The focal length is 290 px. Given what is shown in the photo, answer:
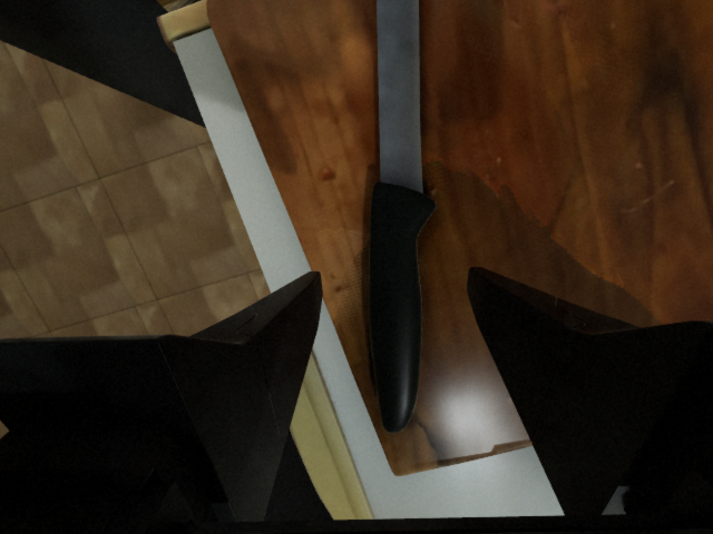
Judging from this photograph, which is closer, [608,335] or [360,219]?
[608,335]

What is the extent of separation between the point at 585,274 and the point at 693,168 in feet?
0.235

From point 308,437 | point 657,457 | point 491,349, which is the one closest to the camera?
point 657,457

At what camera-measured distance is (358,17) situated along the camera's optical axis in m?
0.138

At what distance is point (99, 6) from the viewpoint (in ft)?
0.817

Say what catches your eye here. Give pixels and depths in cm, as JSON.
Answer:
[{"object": "black handled knife", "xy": [396, 399], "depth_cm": 15.8}]

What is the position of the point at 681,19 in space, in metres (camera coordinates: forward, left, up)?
(0.126, -0.151, 0.114)

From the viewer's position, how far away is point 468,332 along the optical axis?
0.167 metres

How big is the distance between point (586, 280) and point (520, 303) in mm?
116

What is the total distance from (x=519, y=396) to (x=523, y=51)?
0.154 m

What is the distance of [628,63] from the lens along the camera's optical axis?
13.1 cm

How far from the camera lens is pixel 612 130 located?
137 mm

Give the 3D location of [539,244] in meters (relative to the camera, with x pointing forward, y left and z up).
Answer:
(0.152, -0.100, 0.012)

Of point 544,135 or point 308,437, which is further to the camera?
point 308,437

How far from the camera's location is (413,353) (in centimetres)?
15.2

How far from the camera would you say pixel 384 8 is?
0.430ft

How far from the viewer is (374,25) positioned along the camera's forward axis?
13.8cm
